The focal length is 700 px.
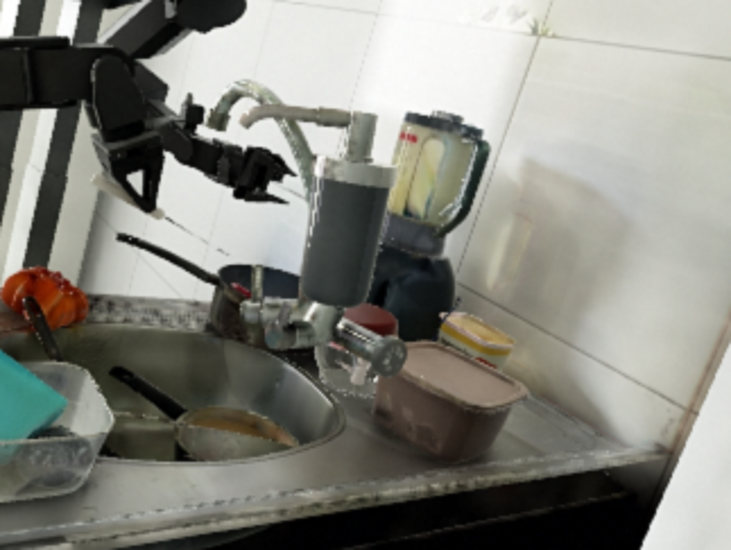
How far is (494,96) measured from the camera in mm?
1269

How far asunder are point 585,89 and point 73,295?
0.833 m

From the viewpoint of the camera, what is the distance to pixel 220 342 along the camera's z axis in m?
0.992

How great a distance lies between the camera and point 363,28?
156.3cm

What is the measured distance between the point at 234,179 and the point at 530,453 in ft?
2.326

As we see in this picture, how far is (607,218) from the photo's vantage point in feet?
3.563

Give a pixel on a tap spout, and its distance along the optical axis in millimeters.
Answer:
(222, 116), 681 millimeters

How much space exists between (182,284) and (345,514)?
988 millimetres

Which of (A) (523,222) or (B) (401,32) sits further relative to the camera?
(B) (401,32)

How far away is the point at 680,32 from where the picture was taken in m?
1.021

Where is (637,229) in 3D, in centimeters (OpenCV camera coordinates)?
(39.4, -6.8, 105.0)

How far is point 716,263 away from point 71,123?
101.2 cm

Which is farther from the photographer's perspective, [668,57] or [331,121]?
[668,57]

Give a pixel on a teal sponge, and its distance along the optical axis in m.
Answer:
(3, 397), 0.550 m

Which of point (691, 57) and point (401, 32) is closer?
point (691, 57)

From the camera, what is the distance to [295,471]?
0.707 m

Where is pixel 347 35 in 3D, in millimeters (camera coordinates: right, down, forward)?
(-43, -562, 1605)

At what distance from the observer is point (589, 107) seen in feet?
3.682

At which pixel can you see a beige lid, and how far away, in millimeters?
(465, 383), 873 millimeters

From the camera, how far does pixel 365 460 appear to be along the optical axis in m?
0.777
